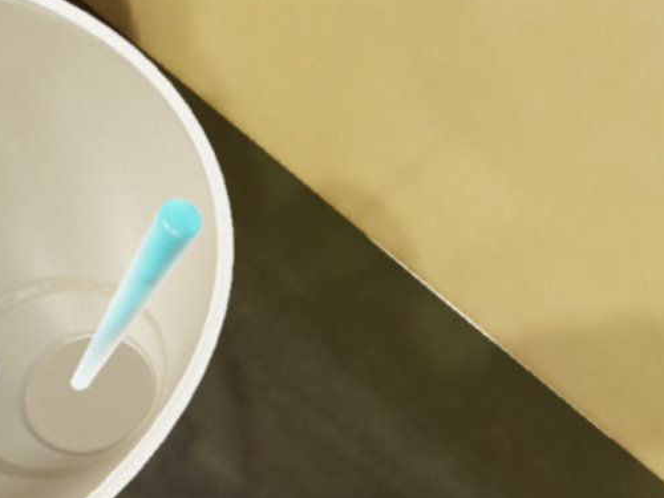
Tell me how far it is between point [306, 197] and the blue stick located at [138, 279]. Around 20.5 centimetres
Roughly how far is point [225, 16] from point [275, 140] in the actual scene? Around 7.1 centimetres
what is distance between point [274, 251] and point [230, 114] Around 9.9 centimetres
depth of the blue stick located at [138, 279] Around 8.7 centimetres
So how far away from us is point [225, 16] in this picture? Around 24.2 centimetres
How far off is point [513, 328] from whoever took this picture? Around 27.2 centimetres
